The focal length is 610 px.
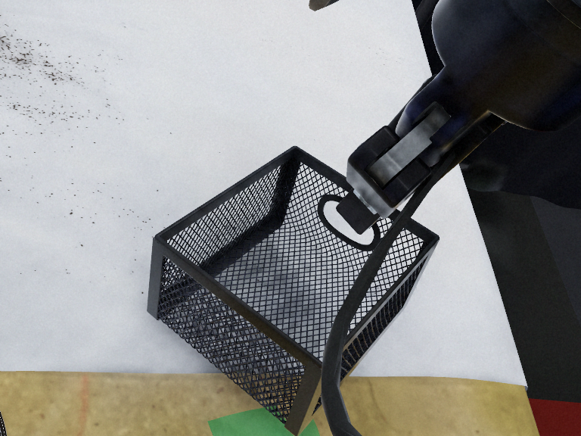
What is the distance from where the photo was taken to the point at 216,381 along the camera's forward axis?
0.32m

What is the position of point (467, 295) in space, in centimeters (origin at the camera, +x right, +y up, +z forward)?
(12.4, -5.5, 42.8)

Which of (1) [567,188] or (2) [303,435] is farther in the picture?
(1) [567,188]

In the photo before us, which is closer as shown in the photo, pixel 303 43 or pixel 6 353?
pixel 6 353

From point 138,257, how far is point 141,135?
9.6cm

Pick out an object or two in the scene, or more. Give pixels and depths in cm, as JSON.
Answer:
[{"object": "black mesh box", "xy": [303, 412], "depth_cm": 26.9}]

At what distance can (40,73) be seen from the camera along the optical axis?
0.40 metres

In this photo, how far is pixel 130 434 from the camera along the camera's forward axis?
0.958ft

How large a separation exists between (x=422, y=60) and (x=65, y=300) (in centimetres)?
42.0

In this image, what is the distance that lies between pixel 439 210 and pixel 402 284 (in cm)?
19.1

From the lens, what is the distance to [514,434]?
37.4 centimetres

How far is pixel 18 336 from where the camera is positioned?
0.30m

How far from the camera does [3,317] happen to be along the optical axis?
0.30 meters

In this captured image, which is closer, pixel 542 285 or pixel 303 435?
pixel 303 435

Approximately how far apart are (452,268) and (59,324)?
268mm

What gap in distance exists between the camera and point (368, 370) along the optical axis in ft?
1.19

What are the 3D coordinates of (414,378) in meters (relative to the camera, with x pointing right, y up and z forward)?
(0.076, -0.098, 0.371)

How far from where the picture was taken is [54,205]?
0.35 meters
